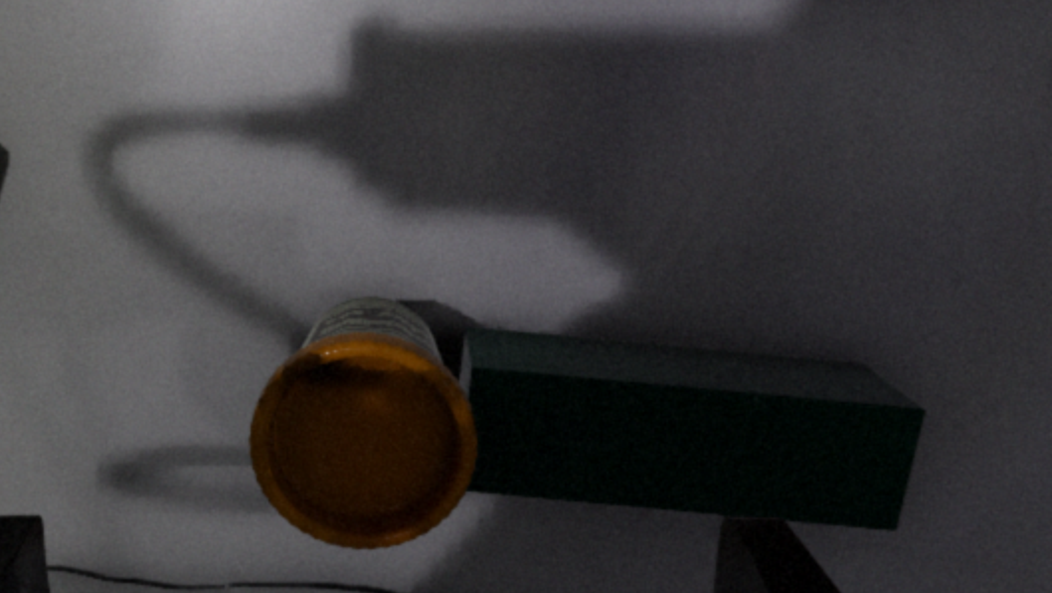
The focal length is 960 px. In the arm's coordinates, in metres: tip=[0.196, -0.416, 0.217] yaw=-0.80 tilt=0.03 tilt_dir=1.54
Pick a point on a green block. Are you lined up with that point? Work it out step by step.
Green block: at (748, 446)
Spot straight below the gripper: (402, 269)
Error right in the picture ~ 0.086 m
Error up in the picture ~ -0.035 m
Picture right, in the arm's axes = (cos(yaw), sin(yaw)) = (cos(-0.80), sin(-0.80)) = (0.697, -0.717)
Picture up, in the arm's axes = (-sin(yaw), cos(yaw)) = (0.717, 0.697)
Move = error right * picture right + error up * picture up = 0.086 * (0.697, -0.717) + (-0.035) * (0.717, 0.697) = (0.035, -0.086) m
Target = tip + move = (0.196, -0.416) + (0.035, -0.086) = (0.231, -0.502) m
Length of the move = sqrt(0.035**2 + (-0.086)**2) = 0.093 m
Lined up (within 0.02 m)? 0.093 >= 0.02, so no
